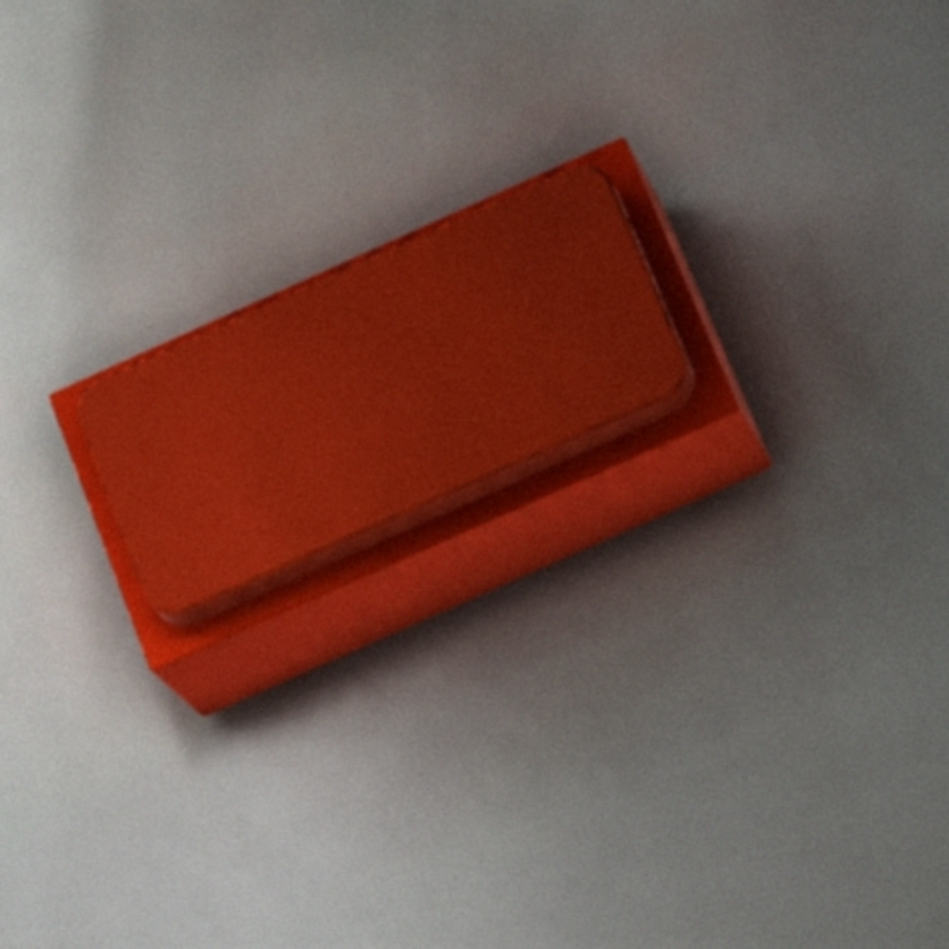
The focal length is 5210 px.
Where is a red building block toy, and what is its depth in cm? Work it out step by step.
Position in the image: (279, 552)
Opposite edges: (109, 561), (701, 300)
Span in pixels = sqrt((701 - 109)**2 + (561 - 300)**2) = 647 px
True span ~ 6.5 cm
Depth = focal length * true span / span in pixels = 5210 * 6.5 / 647 = 52.3 cm
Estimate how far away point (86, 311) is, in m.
0.553
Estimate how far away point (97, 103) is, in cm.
55.9
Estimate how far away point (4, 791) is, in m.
0.539
